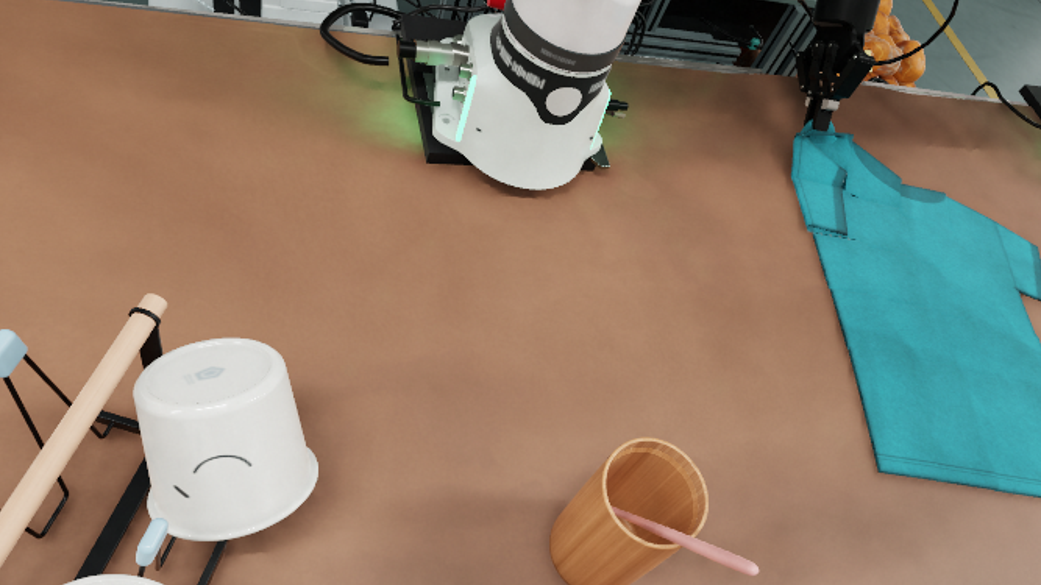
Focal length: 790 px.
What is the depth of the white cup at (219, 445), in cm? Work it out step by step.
Physical size: about 12.1 cm
Edge pixels: (186, 344), (248, 534)
Size in pixels = sqrt((248 - 186)^2 + (534 - 344)^2) = 200 px
Distance = focal length * physical size / size in pixels = 790 * 12.1 / 200 = 47.8 cm
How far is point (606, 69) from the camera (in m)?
0.739
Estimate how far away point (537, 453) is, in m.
0.676
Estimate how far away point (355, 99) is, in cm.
83.0
